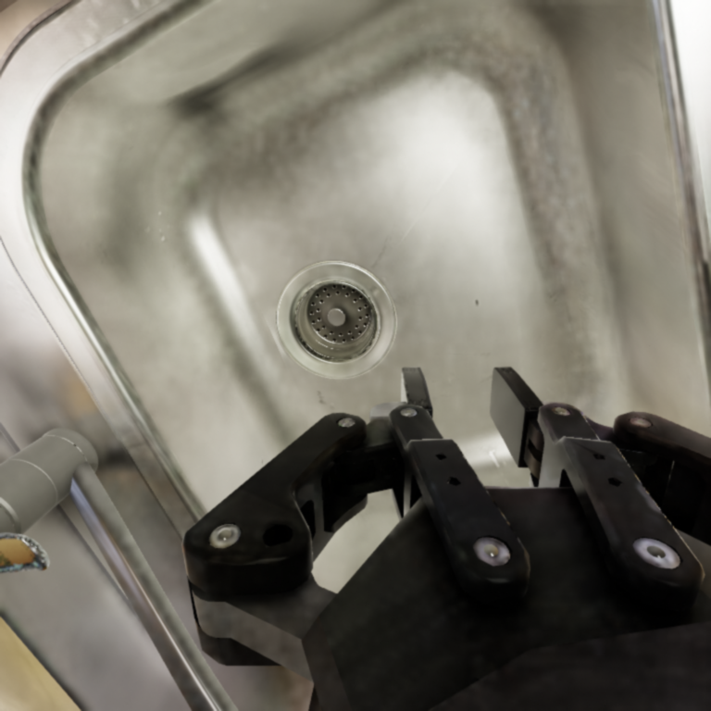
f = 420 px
Input: depth of the faucet located at (209, 694)
A) 112 mm
B) 220 mm
C) 432 mm
D) 57 mm
Output: B)
Input: depth of the sink strainer located at (341, 319)
A) 421 mm
B) 231 mm
Output: A)
Input: depth of the surface at (326, 408)
A) 443 mm
B) 673 mm
Output: A)
Input: depth of the surface at (512, 312)
A) 202 mm
B) 57 mm
C) 380 mm
D) 108 mm
Output: C)
Input: depth of the surface at (627, 550)
A) 67 mm
B) 121 mm
Output: A)
Input: depth of the surface at (523, 43)
A) 664 mm
B) 443 mm
C) 295 mm
Output: C)
